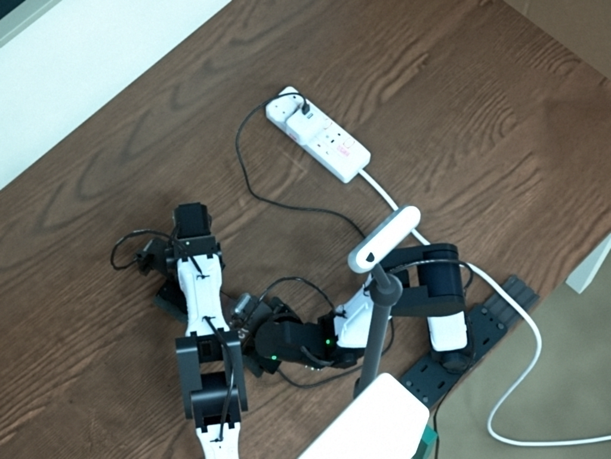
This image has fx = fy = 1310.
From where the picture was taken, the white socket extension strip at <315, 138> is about 2.40 meters away.
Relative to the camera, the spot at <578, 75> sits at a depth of 2.50 meters.
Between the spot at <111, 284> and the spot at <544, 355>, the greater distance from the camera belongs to the spot at <544, 355>.
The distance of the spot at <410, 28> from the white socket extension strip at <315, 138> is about 0.32 meters.
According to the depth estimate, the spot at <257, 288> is 2.31 meters from the camera.
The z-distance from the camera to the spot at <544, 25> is 2.52 meters.
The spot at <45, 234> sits 2.34 meters from the camera.
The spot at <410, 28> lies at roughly 2.53 meters from the camera.
